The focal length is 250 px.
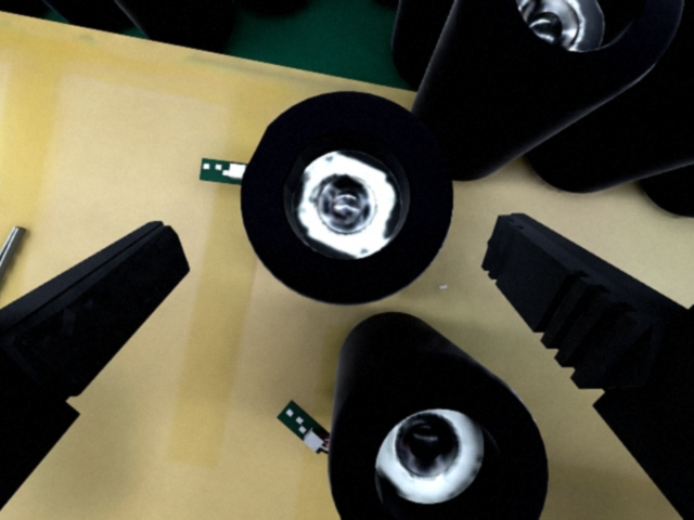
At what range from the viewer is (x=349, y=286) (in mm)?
98

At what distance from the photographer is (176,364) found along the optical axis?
0.204 metres

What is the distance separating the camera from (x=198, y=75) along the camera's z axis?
20.7 cm

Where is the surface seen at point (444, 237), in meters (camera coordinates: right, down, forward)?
(0.039, -0.009, 0.099)

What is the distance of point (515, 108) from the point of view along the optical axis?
11.2 centimetres

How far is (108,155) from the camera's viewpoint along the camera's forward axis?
20.6 cm

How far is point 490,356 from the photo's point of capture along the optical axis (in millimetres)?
203

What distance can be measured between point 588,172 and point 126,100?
0.357m

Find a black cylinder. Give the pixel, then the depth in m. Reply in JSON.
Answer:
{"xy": [418, 424], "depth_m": 0.113}

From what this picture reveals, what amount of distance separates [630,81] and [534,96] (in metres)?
0.036

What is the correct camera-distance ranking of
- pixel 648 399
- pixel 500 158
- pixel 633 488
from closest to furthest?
pixel 648 399, pixel 500 158, pixel 633 488

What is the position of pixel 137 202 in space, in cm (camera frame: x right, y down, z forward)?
(-17.3, -4.8, 20.5)

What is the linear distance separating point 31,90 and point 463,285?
39.2 centimetres

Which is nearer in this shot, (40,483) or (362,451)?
(362,451)

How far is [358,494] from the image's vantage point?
9.7 cm

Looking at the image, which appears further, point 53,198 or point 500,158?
point 53,198

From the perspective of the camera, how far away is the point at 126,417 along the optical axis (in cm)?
20.3

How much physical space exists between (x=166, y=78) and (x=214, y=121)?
5.4 centimetres
